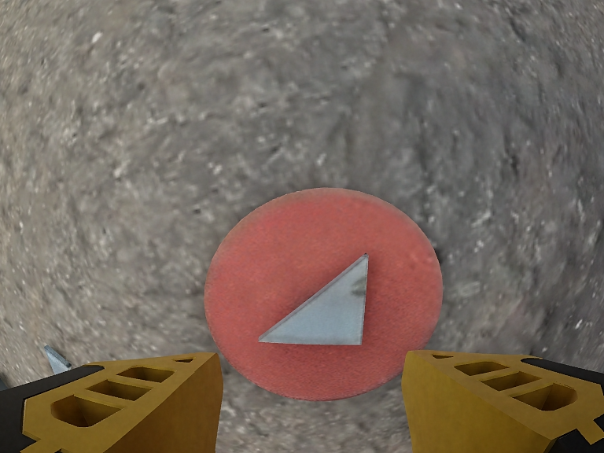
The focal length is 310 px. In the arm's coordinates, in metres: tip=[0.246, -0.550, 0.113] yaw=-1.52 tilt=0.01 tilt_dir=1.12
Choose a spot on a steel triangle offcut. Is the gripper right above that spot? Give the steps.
Steel triangle offcut: at (306, 325)
Going straight down, the gripper lands at: (312, 342)
Gap right in the picture ≈ -0.003 m
Gap up in the picture ≈ 0.006 m
Picture right, in the arm's axes = (cos(yaw), sin(yaw)) = (cos(-1.52), sin(-1.52)) = (0.051, -0.999)
Picture up, in the arm's axes = (-sin(yaw), cos(yaw)) = (0.999, 0.051)
Move = gap right × picture right + gap up × picture up = -0.003 × (0.051, -0.999) + 0.006 × (0.999, 0.051) = (0.006, 0.003) m
Target = tip + move = (0.246, -0.550) + (0.006, 0.003) = (0.252, -0.547) m
Distance to move = √(0.006² + 0.003²) = 0.007 m
Lined up (within 0.02 m)? 0.007 < 0.02, so yes
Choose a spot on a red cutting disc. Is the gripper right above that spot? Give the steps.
Red cutting disc: at (307, 227)
Going straight down, the gripper lands at: (312, 342)
Gap right in the picture ≈ -0.002 m
Gap up in the picture ≈ 0.037 m
Picture right, in the arm's axes = (cos(yaw), sin(yaw)) = (cos(-1.52), sin(-1.52)) = (0.051, -0.999)
Picture up, in the arm's axes = (-sin(yaw), cos(yaw)) = (0.999, 0.051)
Move = gap right × picture right + gap up × picture up = -0.002 × (0.051, -0.999) + 0.037 × (0.999, 0.051) = (0.037, 0.004) m
Target = tip + move = (0.246, -0.550) + (0.037, 0.004) = (0.283, -0.546) m
Distance to move = √(0.037² + 0.004²) = 0.037 m
Lined up (within 0.02 m)? 0.037 ≥ 0.02, so no
